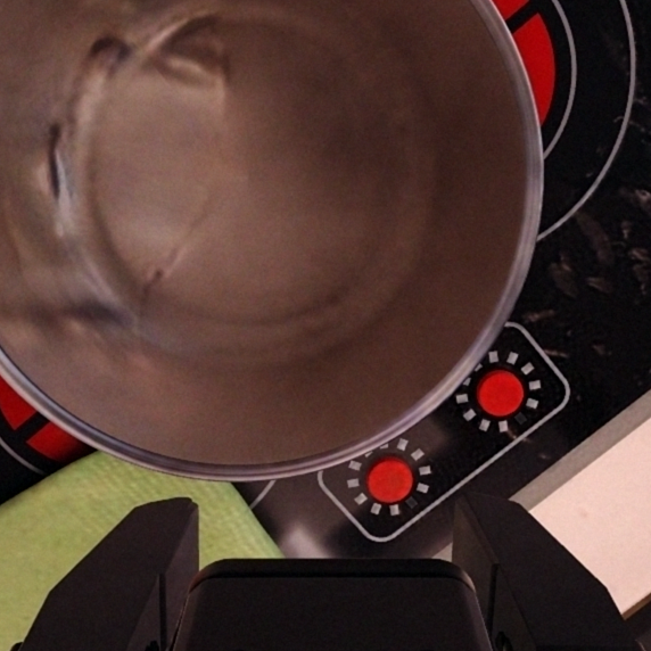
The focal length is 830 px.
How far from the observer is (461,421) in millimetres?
221

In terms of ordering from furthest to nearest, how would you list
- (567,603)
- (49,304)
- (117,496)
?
1. (117,496)
2. (49,304)
3. (567,603)

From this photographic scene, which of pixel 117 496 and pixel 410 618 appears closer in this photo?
pixel 410 618

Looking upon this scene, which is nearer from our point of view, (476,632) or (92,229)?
(476,632)

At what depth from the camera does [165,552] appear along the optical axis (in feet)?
0.43

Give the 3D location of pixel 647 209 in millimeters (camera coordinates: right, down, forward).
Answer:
(81, -29, 210)

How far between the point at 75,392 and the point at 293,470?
0.05 metres

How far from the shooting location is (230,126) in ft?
0.66

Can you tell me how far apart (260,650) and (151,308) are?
5.68 inches

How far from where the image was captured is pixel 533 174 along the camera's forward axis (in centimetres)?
15.9

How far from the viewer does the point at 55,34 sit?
0.18 m

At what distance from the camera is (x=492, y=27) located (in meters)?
0.15

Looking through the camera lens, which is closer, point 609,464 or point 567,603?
point 567,603

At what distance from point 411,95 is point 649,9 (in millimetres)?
61

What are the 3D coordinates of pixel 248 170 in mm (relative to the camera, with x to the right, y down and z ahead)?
(-19, -38, 203)

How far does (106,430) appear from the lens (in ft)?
0.56

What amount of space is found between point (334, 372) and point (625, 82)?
3.95 inches

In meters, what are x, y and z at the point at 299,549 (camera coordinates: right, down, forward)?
(-0.007, 0.061, 0.227)

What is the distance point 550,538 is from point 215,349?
101 millimetres

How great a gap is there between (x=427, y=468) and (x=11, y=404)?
0.11m

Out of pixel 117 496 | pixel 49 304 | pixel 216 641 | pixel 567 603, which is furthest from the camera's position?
pixel 117 496

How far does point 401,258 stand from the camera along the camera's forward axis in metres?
0.21

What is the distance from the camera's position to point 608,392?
0.22 m
